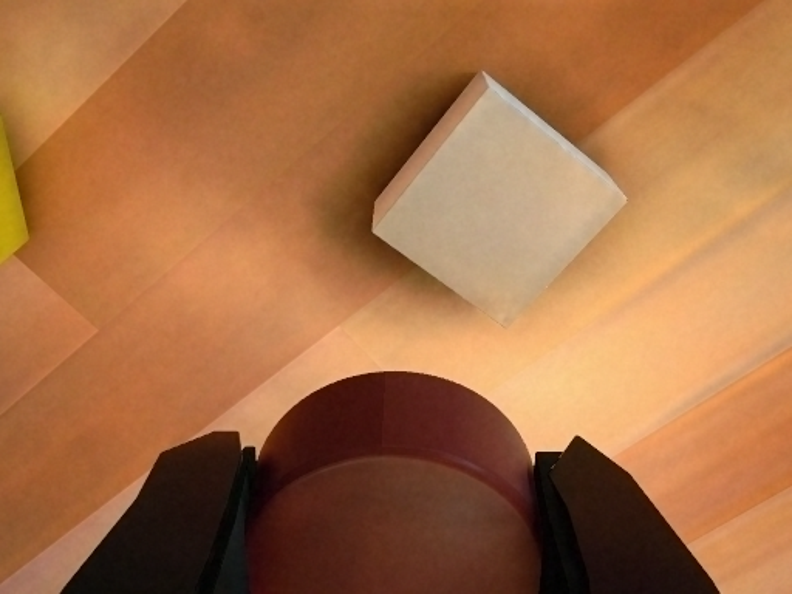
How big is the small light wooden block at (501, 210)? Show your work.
True span ≈ 3.1 cm
Endpoints: (419, 145), (568, 264)
Apparent span = sqrt((568 - 419)^2 + (264 - 145)^2) = 191 px
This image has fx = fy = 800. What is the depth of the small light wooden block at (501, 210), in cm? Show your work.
Distance = focal length * true span / apparent span = 800 * 3.1 / 191 = 13.0 cm
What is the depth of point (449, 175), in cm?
12.5
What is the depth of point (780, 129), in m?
0.136
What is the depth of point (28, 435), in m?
0.166
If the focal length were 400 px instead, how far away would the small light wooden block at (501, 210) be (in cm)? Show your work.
Distance = focal length * true span / apparent span = 400 * 3.1 / 191 = 6.5 cm
